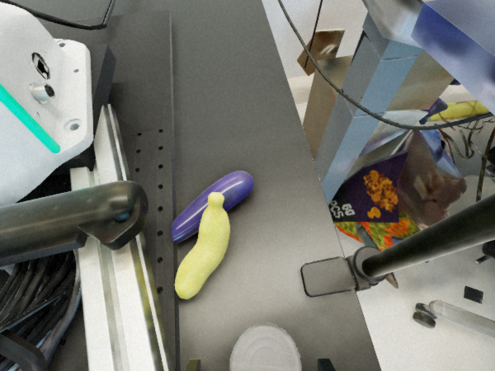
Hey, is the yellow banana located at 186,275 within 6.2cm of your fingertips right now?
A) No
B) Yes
A) No
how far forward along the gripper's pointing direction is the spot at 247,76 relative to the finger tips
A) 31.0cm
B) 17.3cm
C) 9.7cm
B) 17.3cm
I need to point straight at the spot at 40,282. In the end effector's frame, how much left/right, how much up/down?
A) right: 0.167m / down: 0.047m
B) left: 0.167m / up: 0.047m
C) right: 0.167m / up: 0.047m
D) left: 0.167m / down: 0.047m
B) left: 0.167m / up: 0.047m
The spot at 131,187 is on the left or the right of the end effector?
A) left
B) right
A) left
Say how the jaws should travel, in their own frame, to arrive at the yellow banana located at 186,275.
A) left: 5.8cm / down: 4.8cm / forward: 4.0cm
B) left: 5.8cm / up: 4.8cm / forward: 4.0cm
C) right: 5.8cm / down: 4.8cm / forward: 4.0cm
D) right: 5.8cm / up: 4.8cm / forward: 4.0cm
B) left: 5.8cm / up: 4.8cm / forward: 4.0cm
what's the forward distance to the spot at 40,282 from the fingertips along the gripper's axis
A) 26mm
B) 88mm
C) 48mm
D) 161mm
A) 26mm
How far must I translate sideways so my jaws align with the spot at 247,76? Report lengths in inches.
left: 0.5in
